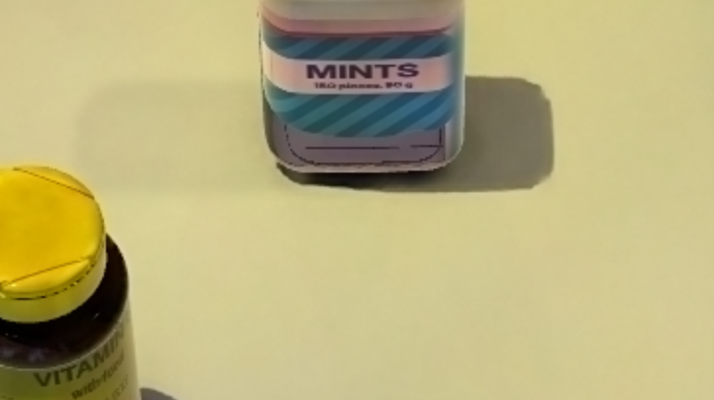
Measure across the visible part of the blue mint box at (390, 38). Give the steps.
Real span: about 5.8 cm
Endpoints: (258, 38), (464, 38)
Span in pixels = 464 - 258 = 206 px
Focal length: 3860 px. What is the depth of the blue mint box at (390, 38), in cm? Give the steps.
Distance = focal length * real span / span in pixels = 3860 * 5.8 / 206 = 108.7 cm
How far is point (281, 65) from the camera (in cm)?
109.3
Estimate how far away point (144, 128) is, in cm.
115.0
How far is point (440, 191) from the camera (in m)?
1.141
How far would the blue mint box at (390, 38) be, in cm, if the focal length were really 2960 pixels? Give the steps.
Distance = focal length * real span / span in pixels = 2960 * 5.8 / 206 = 83.3 cm
